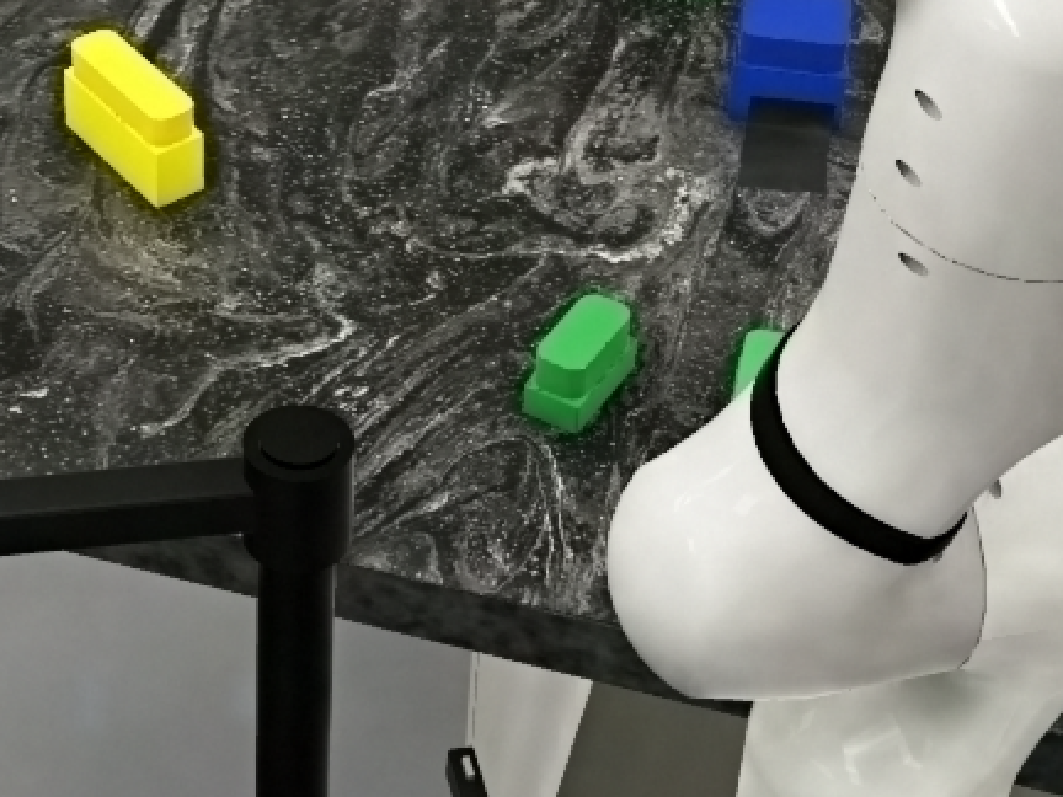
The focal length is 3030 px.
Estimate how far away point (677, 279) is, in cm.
161.6
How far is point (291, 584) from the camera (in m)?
1.065
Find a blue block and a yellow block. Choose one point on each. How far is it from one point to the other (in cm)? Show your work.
Blue block: pixel (805, 47), depth ~ 169.0 cm
Yellow block: pixel (171, 148), depth ~ 165.3 cm
Offset in the image plane ~ 35.8 cm
Depth offset = 169.0 - 165.3 = 3.7 cm
Distance = sqrt(offset in the image plane**2 + depth offset**2) = sqrt(35.8**2 + 3.7**2) = 36.0 cm
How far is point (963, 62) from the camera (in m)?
1.022
